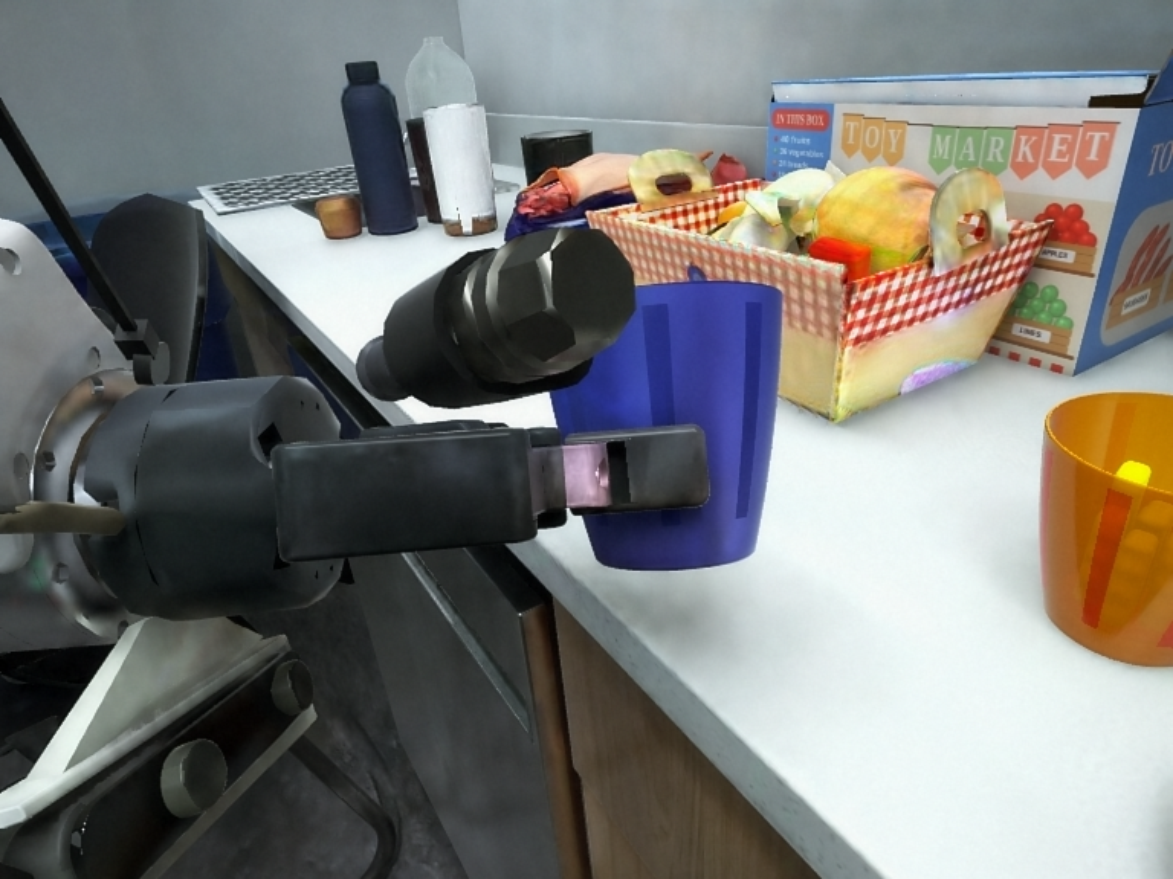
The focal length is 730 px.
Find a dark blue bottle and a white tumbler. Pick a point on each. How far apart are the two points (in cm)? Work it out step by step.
Dark blue bottle: at (376, 157), depth ≈ 97.8 cm
White tumbler: at (455, 191), depth ≈ 95.2 cm
Gap in the image plane ≈ 12.4 cm
Depth gap = 97.8 - 95.2 = 2.6 cm
Distance = √(gap in the image plane² + depth gap²) = √(12.4² + 2.6²) = 12.7 cm
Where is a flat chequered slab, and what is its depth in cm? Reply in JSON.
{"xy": [220, 202], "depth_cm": 140.4}
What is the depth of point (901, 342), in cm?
42.4
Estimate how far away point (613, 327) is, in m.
0.070
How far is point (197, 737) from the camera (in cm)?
21.4
